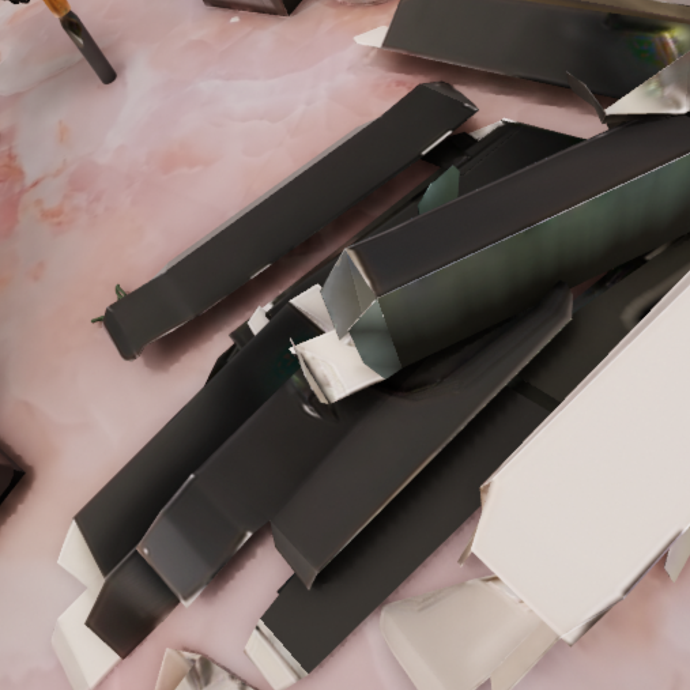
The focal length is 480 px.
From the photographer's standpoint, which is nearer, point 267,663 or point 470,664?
point 470,664

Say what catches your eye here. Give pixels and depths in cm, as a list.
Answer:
- open black carton (423, 291): 19.7 cm
- roll-on bottle (85, 41): 42.0 cm
- open white carton (632, 437): 14.7 cm

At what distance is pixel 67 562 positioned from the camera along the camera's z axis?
23.0 cm

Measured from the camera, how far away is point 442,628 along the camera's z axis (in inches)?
7.24

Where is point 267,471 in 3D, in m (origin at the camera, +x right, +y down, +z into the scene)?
(-0.038, 0.061, 0.225)

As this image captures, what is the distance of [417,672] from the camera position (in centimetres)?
17.6

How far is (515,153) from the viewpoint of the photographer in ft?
0.96

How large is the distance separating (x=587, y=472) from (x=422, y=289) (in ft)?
0.29

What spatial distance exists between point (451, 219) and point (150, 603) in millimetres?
227

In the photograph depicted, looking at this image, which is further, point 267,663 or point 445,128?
point 445,128

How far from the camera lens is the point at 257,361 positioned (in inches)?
9.94

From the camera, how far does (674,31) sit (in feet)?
0.88

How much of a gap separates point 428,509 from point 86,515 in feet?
0.58

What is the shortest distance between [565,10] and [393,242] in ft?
0.65

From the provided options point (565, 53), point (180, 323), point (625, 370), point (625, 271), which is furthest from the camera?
point (565, 53)

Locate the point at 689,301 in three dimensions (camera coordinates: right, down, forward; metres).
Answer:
(0.110, -0.013, 0.159)

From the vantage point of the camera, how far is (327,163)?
11.71 inches

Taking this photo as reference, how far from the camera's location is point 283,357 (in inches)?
9.83
